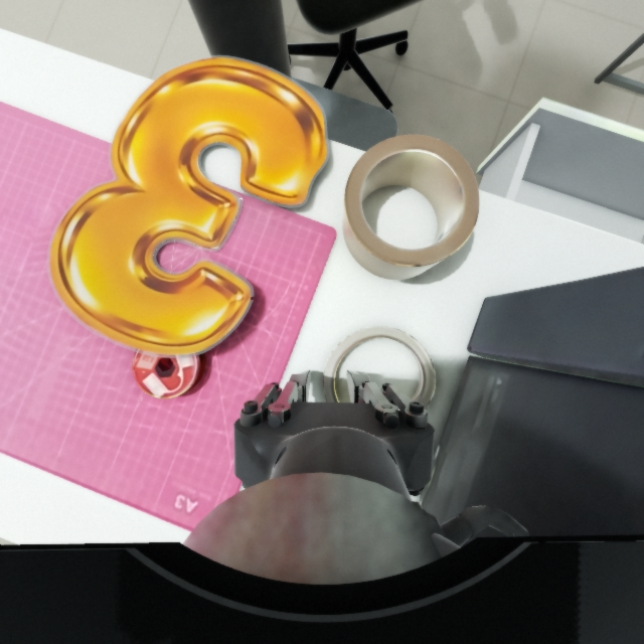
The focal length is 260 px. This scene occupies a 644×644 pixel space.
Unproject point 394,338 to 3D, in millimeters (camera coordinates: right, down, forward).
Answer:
(65, 15, 228)

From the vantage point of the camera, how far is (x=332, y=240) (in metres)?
0.239

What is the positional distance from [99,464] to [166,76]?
0.366 meters

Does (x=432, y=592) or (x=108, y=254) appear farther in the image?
(x=108, y=254)

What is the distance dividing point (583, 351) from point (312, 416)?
0.462ft

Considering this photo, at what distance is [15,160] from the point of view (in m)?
0.245

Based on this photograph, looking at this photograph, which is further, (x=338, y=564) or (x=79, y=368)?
(x=79, y=368)

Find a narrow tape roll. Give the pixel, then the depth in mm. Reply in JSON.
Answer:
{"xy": [337, 353], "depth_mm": 228}

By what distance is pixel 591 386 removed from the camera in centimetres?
12.5

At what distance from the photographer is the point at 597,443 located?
0.115 m

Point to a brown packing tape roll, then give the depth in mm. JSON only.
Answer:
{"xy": [425, 153], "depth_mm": 196}

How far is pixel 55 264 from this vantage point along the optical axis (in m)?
0.227

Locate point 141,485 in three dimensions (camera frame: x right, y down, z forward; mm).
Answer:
(-163, 147, 233)

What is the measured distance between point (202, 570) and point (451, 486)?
0.782ft

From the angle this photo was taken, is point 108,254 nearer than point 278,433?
No

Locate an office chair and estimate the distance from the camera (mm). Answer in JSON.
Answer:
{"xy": [356, 16], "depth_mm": 598}

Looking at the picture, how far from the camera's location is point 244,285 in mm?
223

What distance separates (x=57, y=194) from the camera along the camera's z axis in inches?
9.59

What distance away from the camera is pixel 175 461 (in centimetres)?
23.3

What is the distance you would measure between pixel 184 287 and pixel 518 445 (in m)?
0.272
